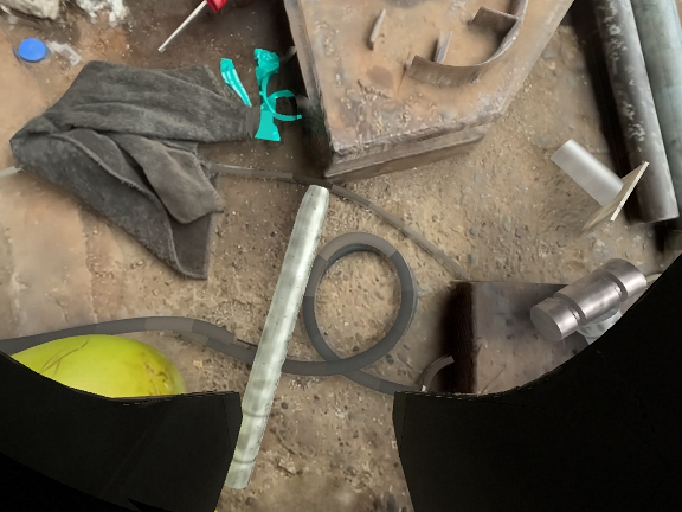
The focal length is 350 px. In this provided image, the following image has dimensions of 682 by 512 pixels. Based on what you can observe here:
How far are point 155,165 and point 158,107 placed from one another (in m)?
0.068

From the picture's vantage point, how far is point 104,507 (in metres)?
0.013

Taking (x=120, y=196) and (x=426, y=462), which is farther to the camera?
(x=120, y=196)

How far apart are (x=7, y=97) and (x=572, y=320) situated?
657 mm

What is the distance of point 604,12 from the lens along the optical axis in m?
0.412

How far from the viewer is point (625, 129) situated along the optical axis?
411 mm

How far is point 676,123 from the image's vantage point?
1.314 feet

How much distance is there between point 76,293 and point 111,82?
24.7cm

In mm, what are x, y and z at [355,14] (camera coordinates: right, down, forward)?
(14, -238, 344)

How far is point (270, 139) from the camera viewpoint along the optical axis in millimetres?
412

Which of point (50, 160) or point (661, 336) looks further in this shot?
point (50, 160)

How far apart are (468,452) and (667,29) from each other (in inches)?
22.16

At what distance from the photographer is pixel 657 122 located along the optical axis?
1.319 ft

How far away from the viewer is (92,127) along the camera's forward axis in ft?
1.202

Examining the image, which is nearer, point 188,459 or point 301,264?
point 188,459

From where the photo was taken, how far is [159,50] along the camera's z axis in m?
0.398

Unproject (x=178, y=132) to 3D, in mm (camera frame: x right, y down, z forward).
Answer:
(-185, -139, 385)
